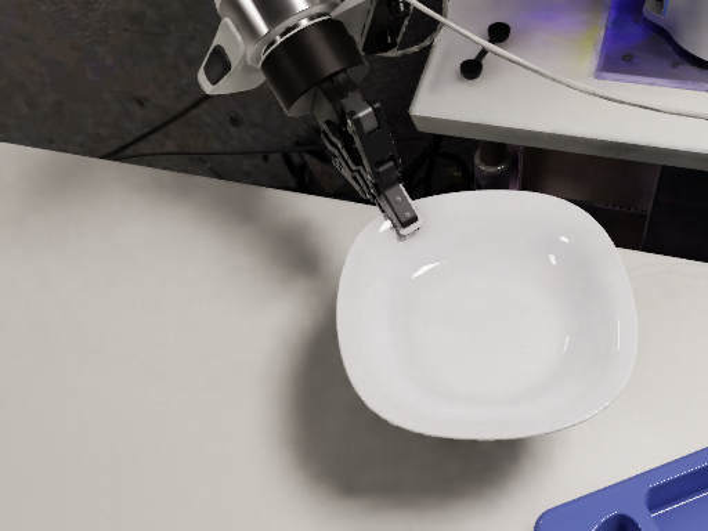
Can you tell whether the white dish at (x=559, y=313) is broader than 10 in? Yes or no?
No
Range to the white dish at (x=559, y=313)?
26.1 in
